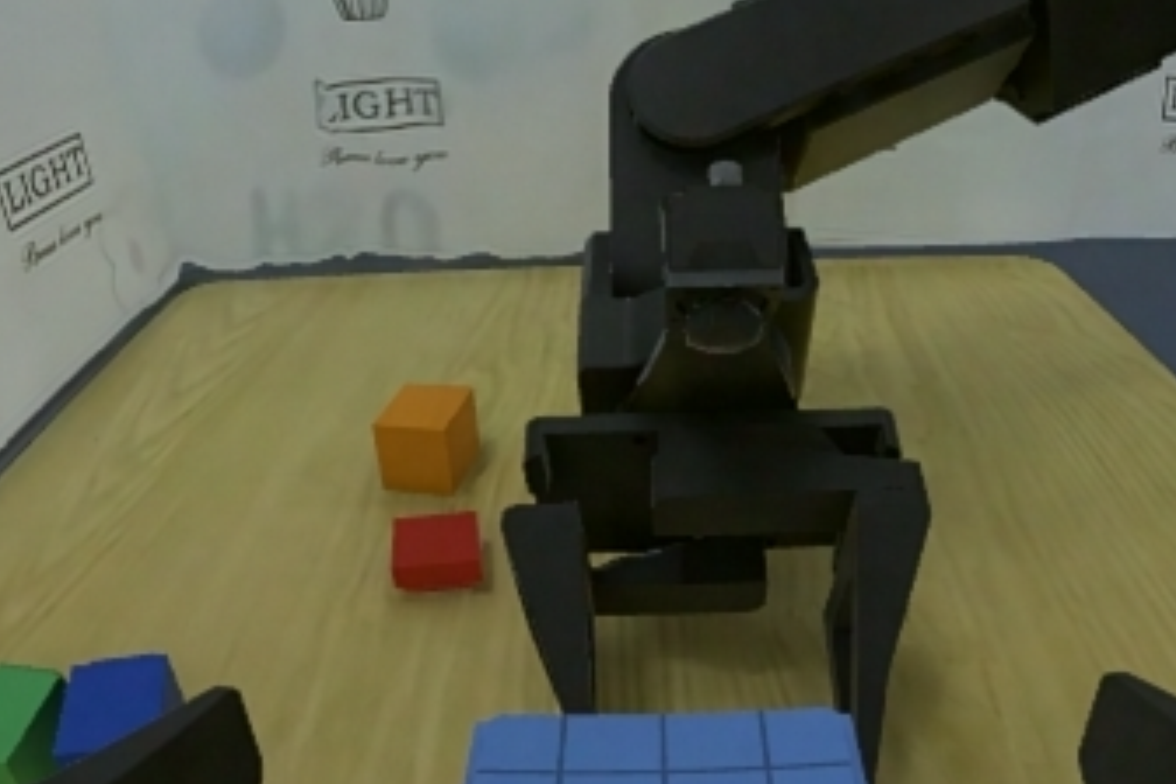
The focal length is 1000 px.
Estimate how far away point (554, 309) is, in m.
0.58
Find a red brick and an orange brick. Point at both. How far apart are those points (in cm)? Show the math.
Red brick: at (449, 554), depth ≈ 34.1 cm
Orange brick: at (421, 453), depth ≈ 39.5 cm
Offset across the image ≈ 3.6 cm
Depth offset = 39.5 − 34.1 = 5.4 cm
Total distance = √(offset across the image² + depth offset²) = √(3.6² + 5.4²) = 6.5 cm
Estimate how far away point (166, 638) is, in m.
0.32
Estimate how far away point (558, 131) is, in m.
0.61
